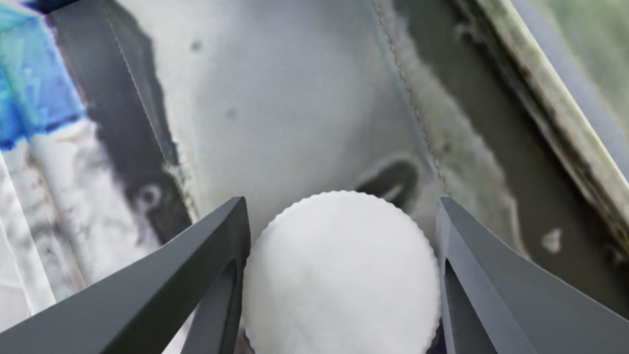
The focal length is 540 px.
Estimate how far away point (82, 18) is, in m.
0.176
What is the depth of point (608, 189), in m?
0.149
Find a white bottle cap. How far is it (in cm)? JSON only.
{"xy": [318, 297], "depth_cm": 12.0}
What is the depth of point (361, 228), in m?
0.123
